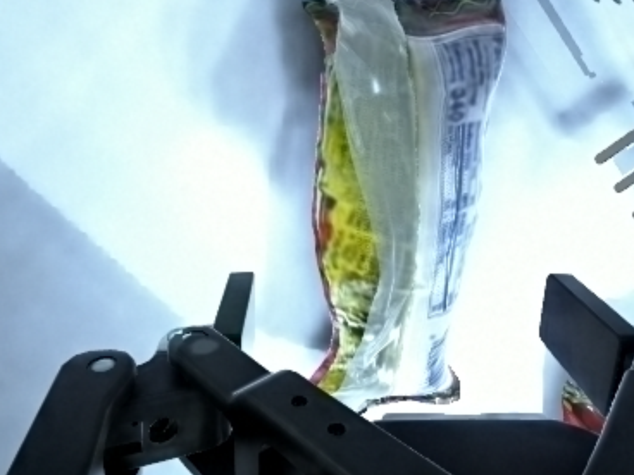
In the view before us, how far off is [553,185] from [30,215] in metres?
0.20

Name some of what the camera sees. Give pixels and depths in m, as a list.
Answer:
- crumpled food packet (374, 73): 0.154 m

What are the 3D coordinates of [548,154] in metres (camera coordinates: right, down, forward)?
(0.089, -0.033, 0.207)

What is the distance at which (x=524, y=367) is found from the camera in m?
0.25

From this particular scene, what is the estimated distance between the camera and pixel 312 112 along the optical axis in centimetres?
19.3

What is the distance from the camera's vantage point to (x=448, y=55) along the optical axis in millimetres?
157

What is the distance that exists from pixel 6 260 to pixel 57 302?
2.6 cm

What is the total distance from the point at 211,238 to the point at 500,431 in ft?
0.47

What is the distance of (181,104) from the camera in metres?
0.19

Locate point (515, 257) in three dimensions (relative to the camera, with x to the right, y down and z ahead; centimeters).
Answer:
(8.2, 0.7, 22.7)

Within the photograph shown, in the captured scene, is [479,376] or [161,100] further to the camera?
[479,376]

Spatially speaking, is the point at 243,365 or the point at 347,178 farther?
the point at 347,178

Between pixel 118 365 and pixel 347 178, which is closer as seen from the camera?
pixel 118 365

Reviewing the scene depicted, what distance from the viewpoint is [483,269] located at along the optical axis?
0.749 feet

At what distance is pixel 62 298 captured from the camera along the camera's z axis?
0.22 metres

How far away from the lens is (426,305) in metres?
0.19

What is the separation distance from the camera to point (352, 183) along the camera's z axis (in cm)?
18.1

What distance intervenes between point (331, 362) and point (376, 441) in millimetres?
128
